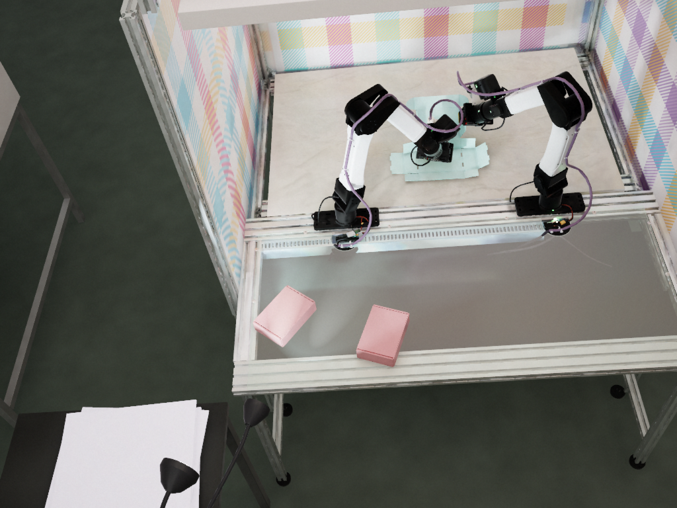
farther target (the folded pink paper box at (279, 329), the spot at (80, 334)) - The spot at (80, 334)
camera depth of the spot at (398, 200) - 7.3ft
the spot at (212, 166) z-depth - 6.0ft
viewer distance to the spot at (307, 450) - 8.4ft
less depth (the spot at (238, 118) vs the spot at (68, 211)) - The spot at (238, 118)
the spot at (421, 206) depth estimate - 7.3ft
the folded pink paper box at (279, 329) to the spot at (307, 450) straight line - 2.6ft
